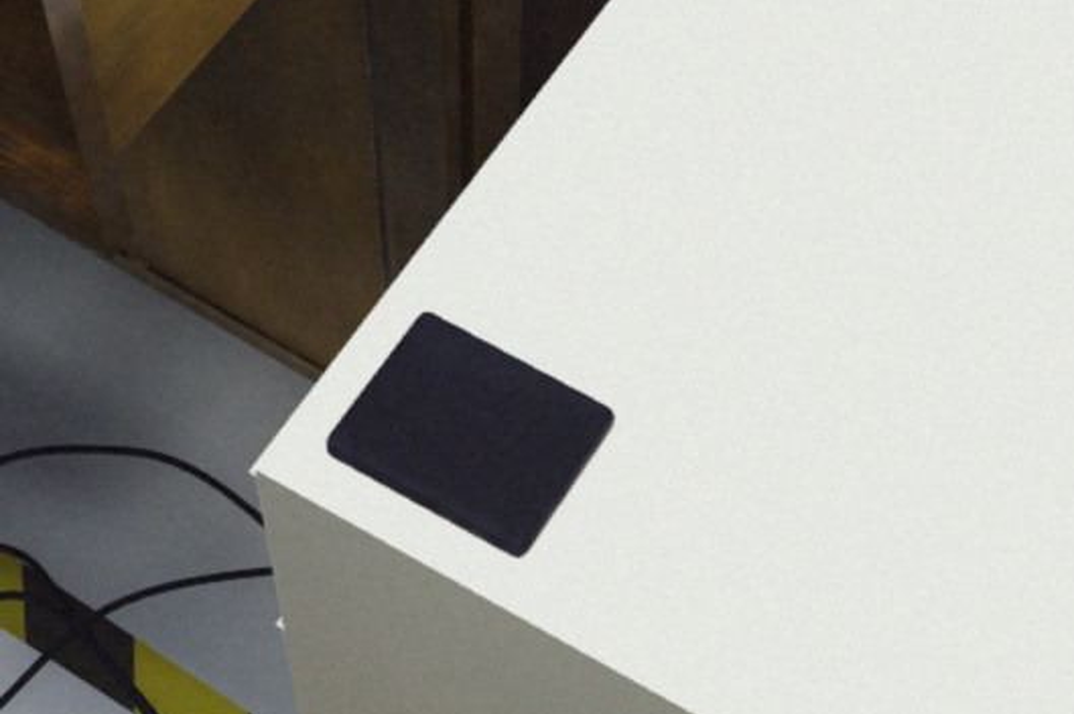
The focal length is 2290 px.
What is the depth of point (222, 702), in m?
1.22
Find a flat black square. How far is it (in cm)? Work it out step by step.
Location: (455, 422)
Edge pixels: (371, 377), (572, 488)
Size in the image = sqrt((572 - 371)^2 + (488 - 377)^2) = 230 px
True size: about 7.4 cm
Depth = focal length * true size / size in the image = 2290 * 7.4 / 230 = 73.7 cm
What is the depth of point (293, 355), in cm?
126.2
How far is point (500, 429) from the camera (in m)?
0.72
